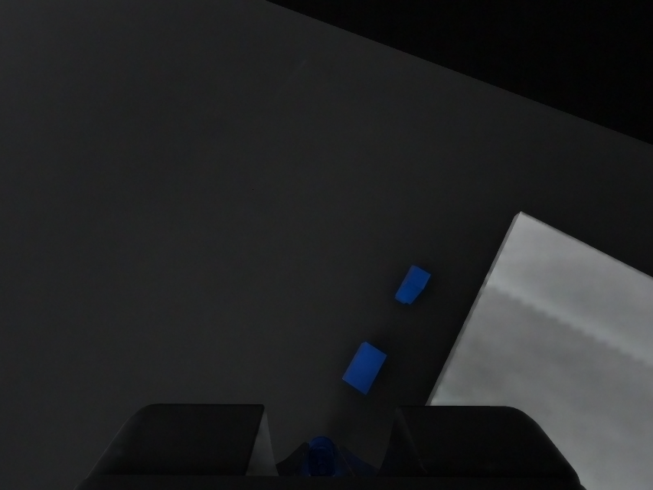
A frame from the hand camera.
**Question:** I need to know: is the small blue block located at (x=417, y=276) nearer the camera than the surface at (x=192, y=44) is?
A) No
B) Yes
**Answer:** B

**Question:** How far from the camera would you say the surface at (x=445, y=180) is?
A) 143 mm
B) 95 mm
C) 215 mm
D) 63 mm
**Answer:** C

**Question:** Out of the surface at (x=625, y=482) and the surface at (x=22, y=83), which one is the farther away?
A) the surface at (x=625, y=482)
B) the surface at (x=22, y=83)
**Answer:** B

**Question:** Compare the depth of the surface at (x=194, y=368) and the surface at (x=393, y=217). Which is farther?
A) the surface at (x=194, y=368)
B) the surface at (x=393, y=217)
**Answer:** B

**Question:** Find the distance between the surface at (x=155, y=78) and the camera.
A) 427 mm
B) 241 mm
**Answer:** B

**Question:** What's the length of the vector from the surface at (x=155, y=78) to the small blue block located at (x=417, y=276)?
A) 80 mm
B) 431 mm
C) 246 mm
D) 141 mm
**Answer:** C

